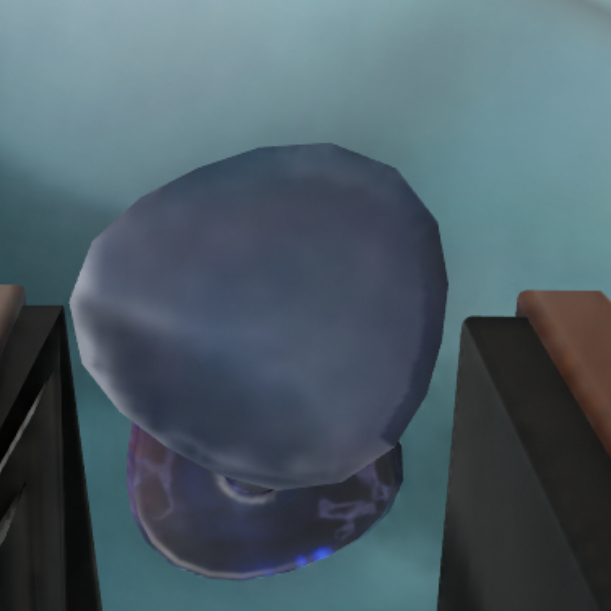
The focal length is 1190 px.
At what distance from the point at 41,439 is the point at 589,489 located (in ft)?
0.071

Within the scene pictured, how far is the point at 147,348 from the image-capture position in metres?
0.063

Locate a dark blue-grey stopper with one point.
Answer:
(288,283)

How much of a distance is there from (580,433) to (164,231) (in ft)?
0.076

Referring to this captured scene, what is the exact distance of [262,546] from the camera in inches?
4.01

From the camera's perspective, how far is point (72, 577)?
0.200 feet

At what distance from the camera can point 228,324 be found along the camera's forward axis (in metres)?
0.062

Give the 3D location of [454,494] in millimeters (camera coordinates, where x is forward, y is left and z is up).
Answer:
(62, -7, -10)

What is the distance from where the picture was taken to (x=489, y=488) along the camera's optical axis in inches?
2.11

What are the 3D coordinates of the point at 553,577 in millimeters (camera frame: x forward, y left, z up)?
(44, -9, -10)

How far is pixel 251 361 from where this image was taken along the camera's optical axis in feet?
0.207

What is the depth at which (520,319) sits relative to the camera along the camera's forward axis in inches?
2.31

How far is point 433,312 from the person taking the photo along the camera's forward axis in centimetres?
6.3
